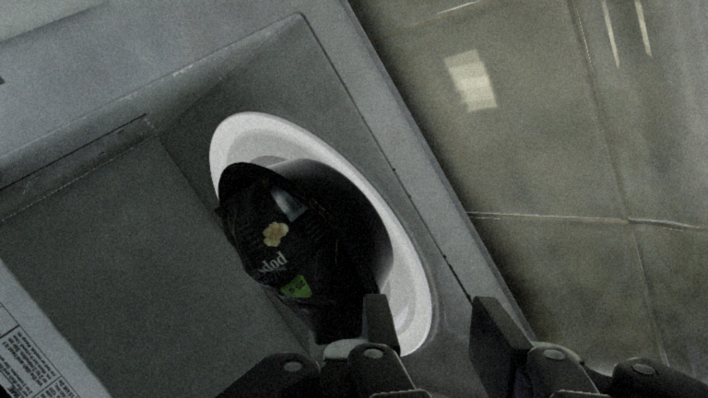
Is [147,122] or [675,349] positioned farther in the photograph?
[147,122]

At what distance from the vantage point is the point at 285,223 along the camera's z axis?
0.377 m

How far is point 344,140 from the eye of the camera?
0.382m

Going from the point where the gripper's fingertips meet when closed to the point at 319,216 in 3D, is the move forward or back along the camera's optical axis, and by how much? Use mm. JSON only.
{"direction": "forward", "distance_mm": 190}

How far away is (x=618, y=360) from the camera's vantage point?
397 mm

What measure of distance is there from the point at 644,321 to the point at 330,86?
0.887ft

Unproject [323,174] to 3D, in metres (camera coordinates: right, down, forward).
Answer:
(-0.023, -0.018, 0.394)

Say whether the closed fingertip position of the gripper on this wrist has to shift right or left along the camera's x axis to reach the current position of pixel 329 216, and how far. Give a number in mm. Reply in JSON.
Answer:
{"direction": "left", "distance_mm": 40}

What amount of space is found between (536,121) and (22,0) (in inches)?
11.16

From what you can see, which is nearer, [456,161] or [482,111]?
[482,111]

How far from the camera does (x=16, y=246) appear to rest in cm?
51.5

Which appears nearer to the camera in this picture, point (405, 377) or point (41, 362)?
point (405, 377)

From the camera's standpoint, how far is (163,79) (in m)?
0.284

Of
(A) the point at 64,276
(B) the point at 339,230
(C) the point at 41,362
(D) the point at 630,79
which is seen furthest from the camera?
(A) the point at 64,276

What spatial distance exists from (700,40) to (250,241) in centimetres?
29.7

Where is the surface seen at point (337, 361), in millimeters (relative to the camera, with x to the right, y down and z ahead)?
(-4, 40, 128)

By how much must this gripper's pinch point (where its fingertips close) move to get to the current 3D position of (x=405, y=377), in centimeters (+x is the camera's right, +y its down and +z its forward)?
(-1.3, -0.3, -5.7)

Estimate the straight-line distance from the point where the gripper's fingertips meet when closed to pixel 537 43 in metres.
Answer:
0.205

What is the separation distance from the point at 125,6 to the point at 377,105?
0.548 feet

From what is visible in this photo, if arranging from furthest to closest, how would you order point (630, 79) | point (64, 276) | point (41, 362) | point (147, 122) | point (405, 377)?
point (64, 276) → point (147, 122) → point (630, 79) → point (41, 362) → point (405, 377)

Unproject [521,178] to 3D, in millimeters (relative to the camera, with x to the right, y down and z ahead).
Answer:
(116, -14, 363)

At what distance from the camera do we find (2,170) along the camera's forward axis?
286 mm

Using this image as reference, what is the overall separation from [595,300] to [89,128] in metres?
0.363

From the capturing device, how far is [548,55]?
11.87 inches

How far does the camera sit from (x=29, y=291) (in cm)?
51.7

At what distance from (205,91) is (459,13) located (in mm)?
243

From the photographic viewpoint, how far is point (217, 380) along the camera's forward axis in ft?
2.005
